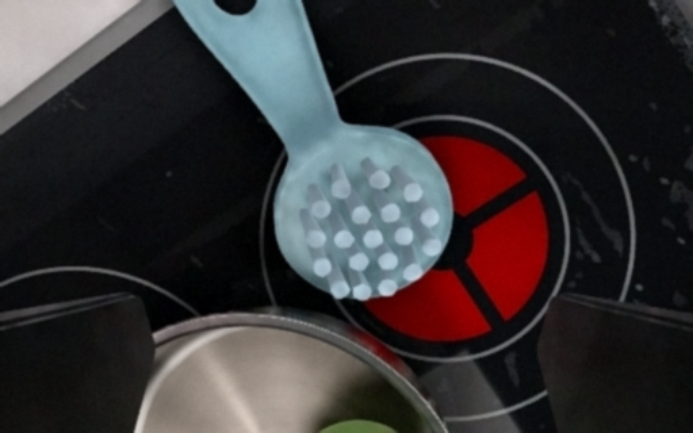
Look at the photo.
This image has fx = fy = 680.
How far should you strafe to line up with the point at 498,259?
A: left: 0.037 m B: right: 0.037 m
B
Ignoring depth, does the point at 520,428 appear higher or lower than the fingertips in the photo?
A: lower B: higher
A
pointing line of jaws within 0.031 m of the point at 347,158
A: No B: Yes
B
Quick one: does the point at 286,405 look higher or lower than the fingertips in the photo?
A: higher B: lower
B
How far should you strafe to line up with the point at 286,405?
Left: 0.015 m.
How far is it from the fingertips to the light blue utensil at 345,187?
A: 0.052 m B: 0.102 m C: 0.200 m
A
